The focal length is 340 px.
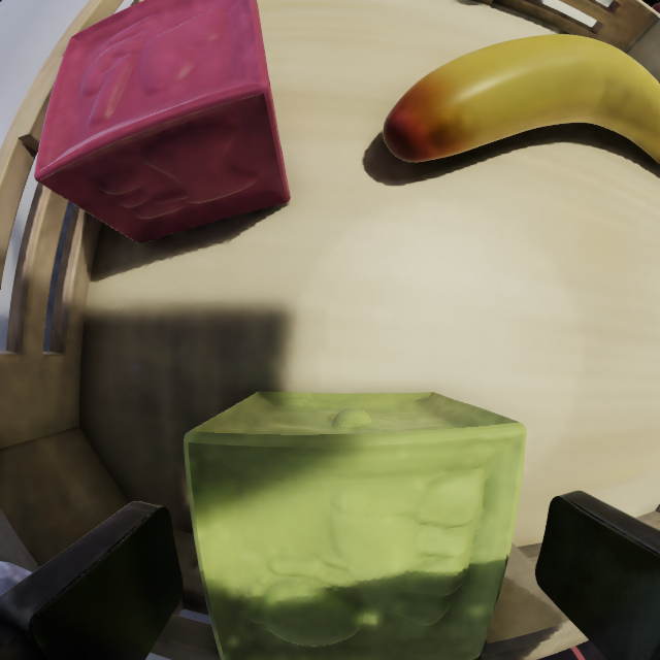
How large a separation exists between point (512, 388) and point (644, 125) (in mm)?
133

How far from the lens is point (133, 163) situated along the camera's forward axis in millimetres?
62

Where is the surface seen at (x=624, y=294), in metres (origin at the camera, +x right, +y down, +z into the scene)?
(0.119, -0.014, 0.100)

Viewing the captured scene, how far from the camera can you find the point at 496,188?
0.102m

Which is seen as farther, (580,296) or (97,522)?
(580,296)

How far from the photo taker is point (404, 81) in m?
0.104

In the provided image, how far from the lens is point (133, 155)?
59 mm

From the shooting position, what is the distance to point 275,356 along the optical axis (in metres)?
0.098

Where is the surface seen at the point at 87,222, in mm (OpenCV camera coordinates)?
(-84, -37, 92)

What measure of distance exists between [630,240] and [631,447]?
0.287ft

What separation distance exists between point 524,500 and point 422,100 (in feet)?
0.434

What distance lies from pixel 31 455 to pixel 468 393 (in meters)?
0.135

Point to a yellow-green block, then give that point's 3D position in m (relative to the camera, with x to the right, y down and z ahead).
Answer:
(403, 558), at (0.012, 0.037, 0.045)

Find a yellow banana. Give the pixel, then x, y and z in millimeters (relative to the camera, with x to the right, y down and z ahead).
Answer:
(605, 97), at (103, -86, 75)

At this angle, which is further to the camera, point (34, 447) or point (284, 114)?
point (284, 114)

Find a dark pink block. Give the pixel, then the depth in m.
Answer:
[166,154], 0.062 m

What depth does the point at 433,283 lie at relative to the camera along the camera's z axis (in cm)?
10.0

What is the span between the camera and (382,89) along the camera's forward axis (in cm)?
10.4

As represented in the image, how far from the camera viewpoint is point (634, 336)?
9.9 centimetres

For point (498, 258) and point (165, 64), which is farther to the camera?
point (498, 258)
